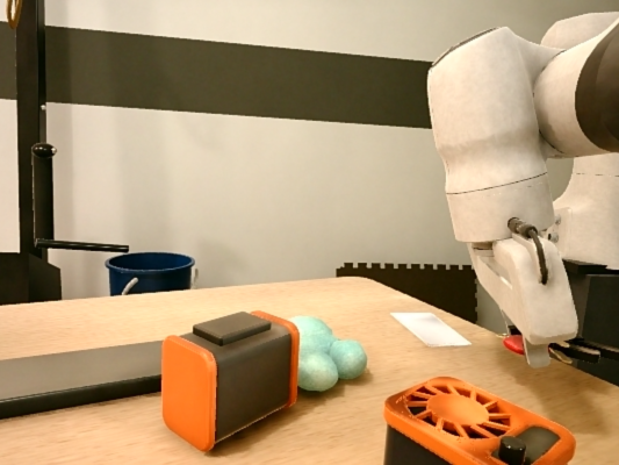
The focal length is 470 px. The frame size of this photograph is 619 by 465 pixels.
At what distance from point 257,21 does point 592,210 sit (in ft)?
4.32

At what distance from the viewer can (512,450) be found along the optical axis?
0.609 ft

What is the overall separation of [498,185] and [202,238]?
1.46 meters

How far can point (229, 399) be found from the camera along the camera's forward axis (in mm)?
330

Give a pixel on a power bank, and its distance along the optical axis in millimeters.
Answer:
(141, 365), 417 millimeters

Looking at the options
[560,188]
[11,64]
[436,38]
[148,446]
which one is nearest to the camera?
[148,446]

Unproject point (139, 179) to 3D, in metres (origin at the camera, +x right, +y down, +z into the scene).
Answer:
(-0.606, -0.189, 1.668)

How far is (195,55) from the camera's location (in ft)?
5.34

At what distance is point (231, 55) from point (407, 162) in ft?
2.49

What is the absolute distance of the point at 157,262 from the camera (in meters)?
1.64

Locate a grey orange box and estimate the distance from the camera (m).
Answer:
(222, 359), 0.321 m

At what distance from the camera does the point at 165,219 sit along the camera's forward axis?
1704 mm

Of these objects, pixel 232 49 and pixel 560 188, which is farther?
pixel 560 188

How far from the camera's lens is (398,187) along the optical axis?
1819 mm

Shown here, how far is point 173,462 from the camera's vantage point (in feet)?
1.04

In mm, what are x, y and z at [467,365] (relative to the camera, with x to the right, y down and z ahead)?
(168, 141, 495)

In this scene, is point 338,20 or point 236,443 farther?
point 338,20

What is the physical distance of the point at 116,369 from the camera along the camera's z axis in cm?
40.8

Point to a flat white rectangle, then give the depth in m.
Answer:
(423, 327), 0.596 m

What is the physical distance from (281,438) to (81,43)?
1.63 m
